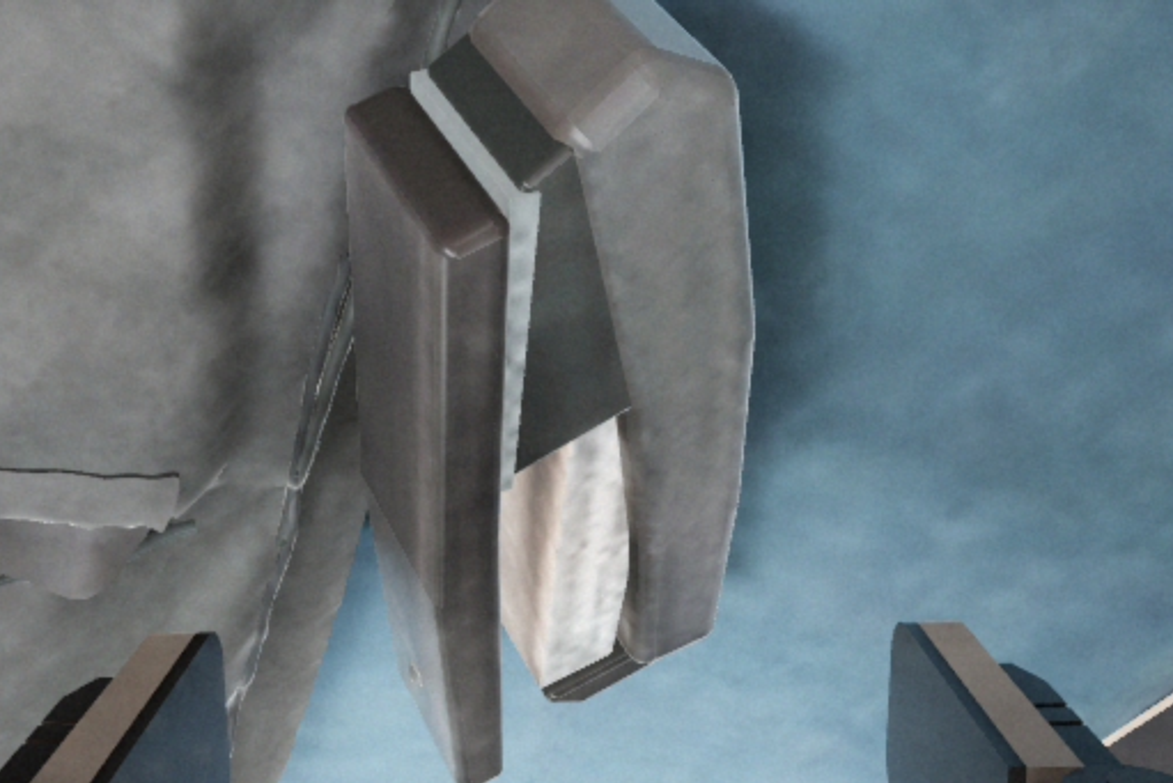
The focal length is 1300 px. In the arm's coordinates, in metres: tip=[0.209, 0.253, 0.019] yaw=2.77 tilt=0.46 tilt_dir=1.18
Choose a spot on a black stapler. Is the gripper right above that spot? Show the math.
Black stapler: pixel (531, 405)
Spot straight below the gripper: (560, 480)
Offset right in the picture ≈ -0.004 m
Offset up in the picture ≈ 0.022 m
Picture right, in the arm's axes = (cos(yaw), sin(yaw)) = (cos(2.77), sin(2.77)) = (-0.932, 0.363)
Picture up, in the arm's axes = (-sin(yaw), cos(yaw)) = (-0.363, -0.932)
Move = offset right × picture right + offset up × picture up = -0.004 × (-0.932, 0.363) + 0.022 × (-0.363, -0.932) = (-0.004, -0.022) m
Target = tip + move = (0.209, 0.253) + (-0.004, -0.022) = (0.205, 0.231) m
Length of the move = √((-0.004)² + (-0.022)²) = 0.022 m
Lined up (within 0.02 m)? 0.022 ≥ 0.02, so no
